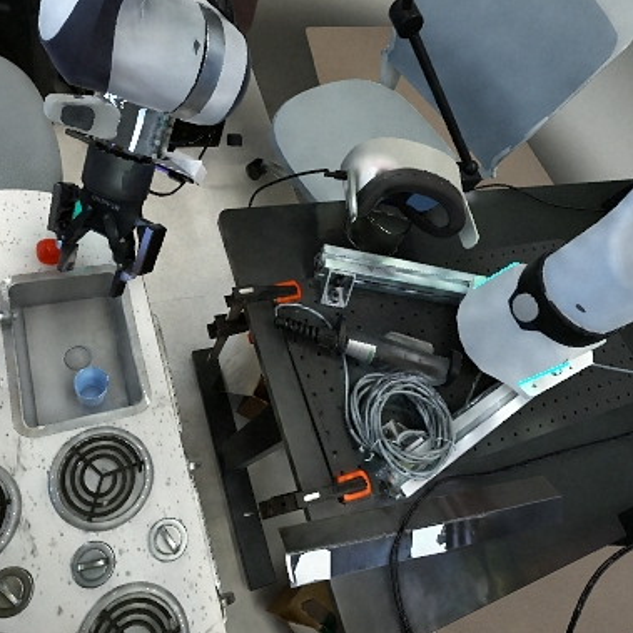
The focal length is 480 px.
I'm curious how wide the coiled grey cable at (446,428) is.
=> 142 millimetres.
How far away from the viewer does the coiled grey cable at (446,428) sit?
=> 601 millimetres.
